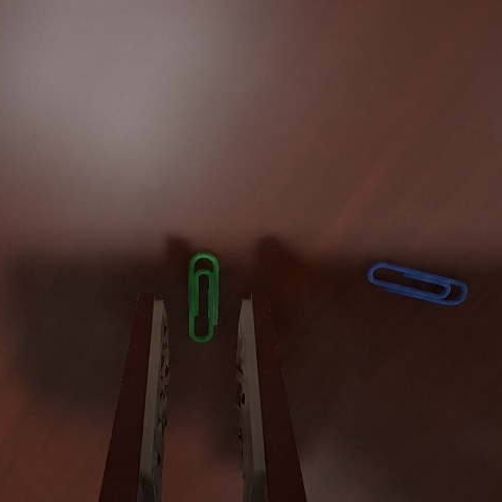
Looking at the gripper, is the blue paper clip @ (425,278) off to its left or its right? right
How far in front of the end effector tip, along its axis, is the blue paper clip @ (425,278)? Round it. 0.02 m
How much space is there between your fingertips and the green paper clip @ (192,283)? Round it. 0.02 m
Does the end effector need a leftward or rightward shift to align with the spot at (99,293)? left
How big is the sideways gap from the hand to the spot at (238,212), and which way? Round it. right 0.01 m
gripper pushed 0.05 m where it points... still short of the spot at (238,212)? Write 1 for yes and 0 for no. 0
